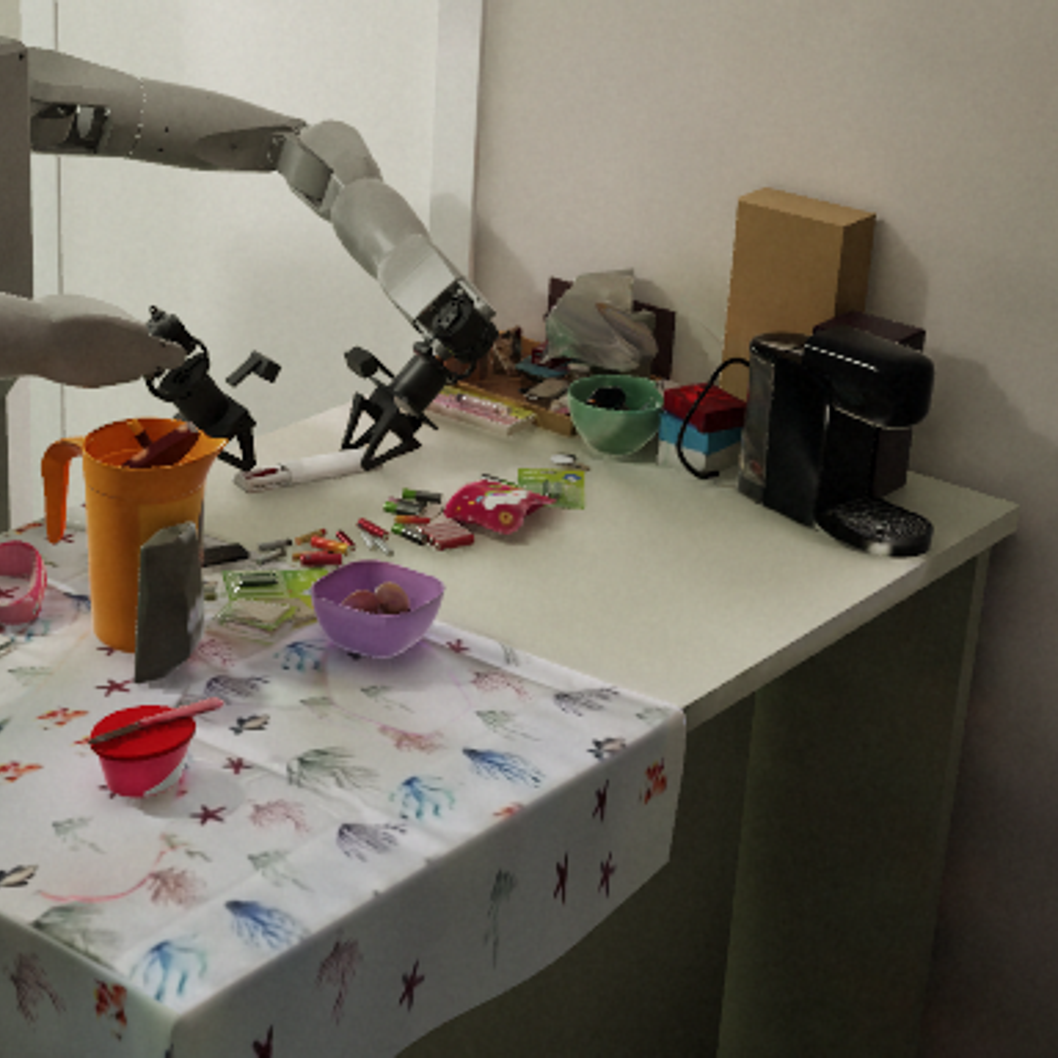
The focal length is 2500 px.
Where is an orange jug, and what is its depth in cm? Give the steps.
Location: (122, 461)
Endpoints: (94, 636), (142, 416)
Apparent size = √((142 − 94)² + (636 − 416)²) = 225 px
True size ≈ 24.6 cm
Distance = focal length × true size / apparent size = 2500 × 24.6 / 225 = 273.3 cm
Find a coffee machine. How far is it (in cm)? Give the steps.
Location: (836, 406)
Endpoints: (848, 542), (851, 328)
Apparent size = √((851 − 848)² + (542 − 328)²) = 214 px
True size ≈ 26.0 cm
Distance = focal length × true size / apparent size = 2500 × 26.0 / 214 = 303.7 cm
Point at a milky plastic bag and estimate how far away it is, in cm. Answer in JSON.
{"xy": [602, 312], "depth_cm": 333.5}
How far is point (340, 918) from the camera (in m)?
2.247
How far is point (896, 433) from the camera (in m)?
3.148
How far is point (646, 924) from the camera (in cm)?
343.9
